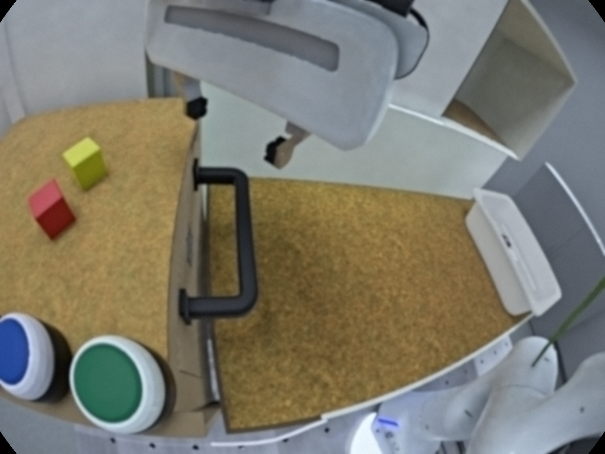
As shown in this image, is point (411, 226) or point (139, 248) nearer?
point (139, 248)

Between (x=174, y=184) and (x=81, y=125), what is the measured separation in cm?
22.4

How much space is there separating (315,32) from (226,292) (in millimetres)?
370

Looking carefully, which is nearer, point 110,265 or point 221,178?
point 110,265

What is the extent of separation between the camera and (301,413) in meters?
0.294

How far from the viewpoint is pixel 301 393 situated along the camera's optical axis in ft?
1.027

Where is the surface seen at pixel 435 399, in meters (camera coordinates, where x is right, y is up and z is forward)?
(0.253, -0.327, 0.352)

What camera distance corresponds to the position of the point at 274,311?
0.384 metres

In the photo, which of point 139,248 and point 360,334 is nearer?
point 139,248

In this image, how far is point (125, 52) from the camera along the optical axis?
0.242 metres

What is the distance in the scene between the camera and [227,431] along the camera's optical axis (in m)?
0.253

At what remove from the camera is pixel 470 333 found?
1.450 feet

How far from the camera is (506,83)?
61.9cm

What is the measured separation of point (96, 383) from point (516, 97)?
1.160 meters

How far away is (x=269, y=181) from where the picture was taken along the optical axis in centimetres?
55.4

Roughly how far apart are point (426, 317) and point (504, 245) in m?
0.316

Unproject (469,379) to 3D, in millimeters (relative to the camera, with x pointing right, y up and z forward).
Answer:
(528, -480, 567)
